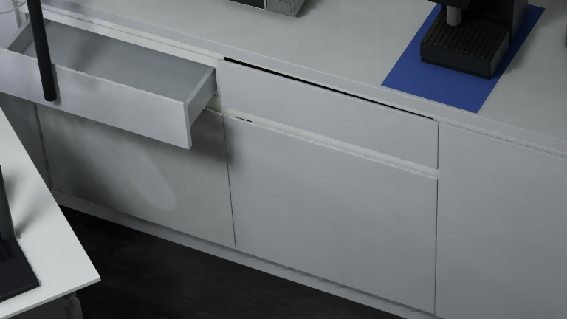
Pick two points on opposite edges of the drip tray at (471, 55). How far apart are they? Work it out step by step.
True span ≈ 19.6 cm
Edge pixels: (425, 34), (504, 54)
Apparent span = √((504 − 425)² + (54 − 34)²) = 81 px
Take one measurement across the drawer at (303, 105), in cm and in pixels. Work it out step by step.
True span ≈ 59.4 cm
Edge pixels: (219, 81), (438, 145)
Apparent span = √((438 − 219)² + (145 − 81)²) = 228 px
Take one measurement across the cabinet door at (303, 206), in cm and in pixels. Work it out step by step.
True span ≈ 59.6 cm
Edge pixels: (229, 184), (436, 246)
Apparent span = √((436 − 229)² + (246 − 184)²) = 216 px
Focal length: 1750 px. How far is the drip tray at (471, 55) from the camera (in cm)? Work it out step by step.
Distance from the camera = focal length × true span / apparent span = 1750 × 19.6 / 81 = 423.5 cm
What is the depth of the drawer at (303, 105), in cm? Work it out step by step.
Distance from the camera = focal length × true span / apparent span = 1750 × 59.4 / 228 = 455.9 cm
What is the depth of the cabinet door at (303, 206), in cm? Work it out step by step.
Distance from the camera = focal length × true span / apparent span = 1750 × 59.6 / 216 = 482.9 cm
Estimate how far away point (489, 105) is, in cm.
413.5
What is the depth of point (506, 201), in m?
4.267
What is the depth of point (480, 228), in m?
4.375
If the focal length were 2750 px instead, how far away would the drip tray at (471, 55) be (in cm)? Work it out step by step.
Distance from the camera = focal length × true span / apparent span = 2750 × 19.6 / 81 = 665.4 cm
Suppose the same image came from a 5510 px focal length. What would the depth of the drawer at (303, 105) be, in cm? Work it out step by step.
Distance from the camera = focal length × true span / apparent span = 5510 × 59.4 / 228 = 1435.5 cm
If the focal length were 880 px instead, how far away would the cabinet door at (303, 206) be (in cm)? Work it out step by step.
Distance from the camera = focal length × true span / apparent span = 880 × 59.6 / 216 = 242.8 cm
